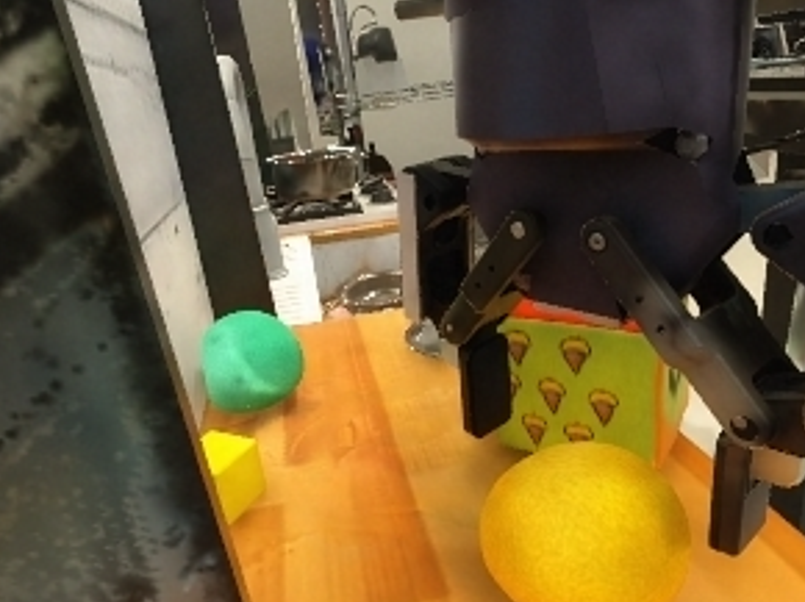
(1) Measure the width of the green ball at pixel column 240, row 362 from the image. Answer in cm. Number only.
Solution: 6.0
